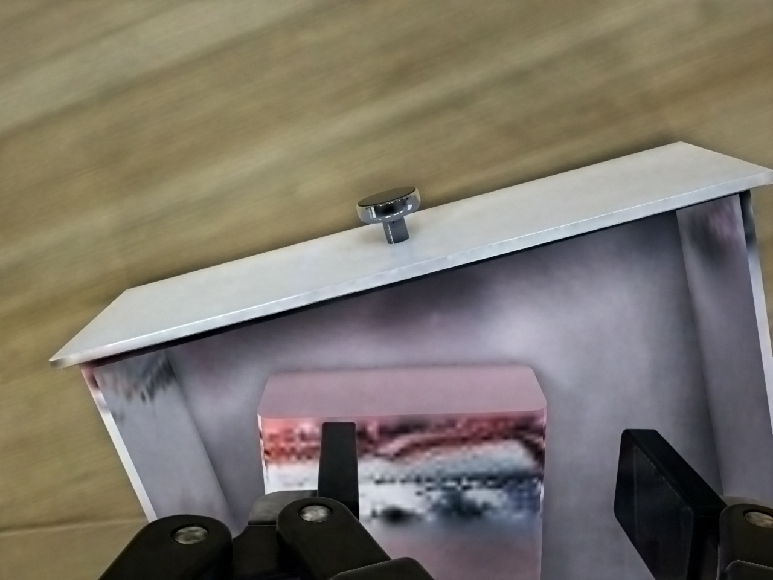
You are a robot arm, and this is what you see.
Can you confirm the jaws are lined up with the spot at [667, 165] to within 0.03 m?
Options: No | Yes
No
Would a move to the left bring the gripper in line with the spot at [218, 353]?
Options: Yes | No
Yes
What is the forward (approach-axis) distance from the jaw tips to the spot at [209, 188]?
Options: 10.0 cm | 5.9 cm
5.9 cm
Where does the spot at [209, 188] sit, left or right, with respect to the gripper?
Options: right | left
left
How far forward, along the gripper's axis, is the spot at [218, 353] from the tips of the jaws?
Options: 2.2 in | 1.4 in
2.2 in
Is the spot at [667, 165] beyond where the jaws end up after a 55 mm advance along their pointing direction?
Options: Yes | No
No
